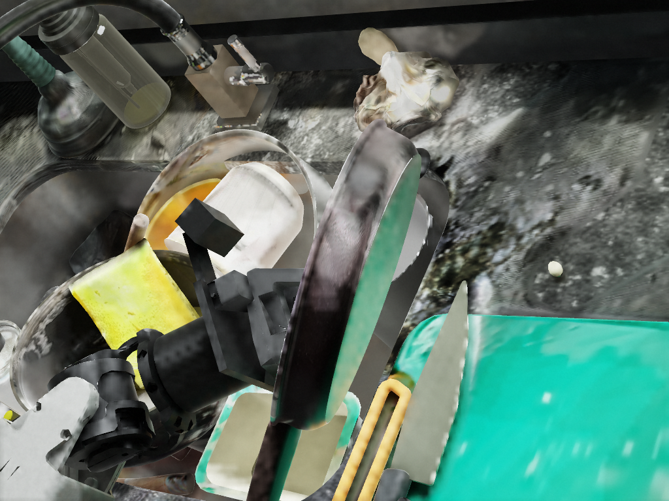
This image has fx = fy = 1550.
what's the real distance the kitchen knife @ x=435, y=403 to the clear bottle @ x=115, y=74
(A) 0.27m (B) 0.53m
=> (B) 0.53m
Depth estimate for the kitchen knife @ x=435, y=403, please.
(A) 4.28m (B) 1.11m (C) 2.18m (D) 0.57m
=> (B) 1.11m
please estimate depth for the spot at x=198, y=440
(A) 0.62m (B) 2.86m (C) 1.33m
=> (C) 1.33m
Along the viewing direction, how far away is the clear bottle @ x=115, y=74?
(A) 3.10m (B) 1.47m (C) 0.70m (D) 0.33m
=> (B) 1.47m
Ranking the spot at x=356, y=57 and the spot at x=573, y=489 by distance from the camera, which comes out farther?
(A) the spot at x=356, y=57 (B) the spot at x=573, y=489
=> (A) the spot at x=356, y=57
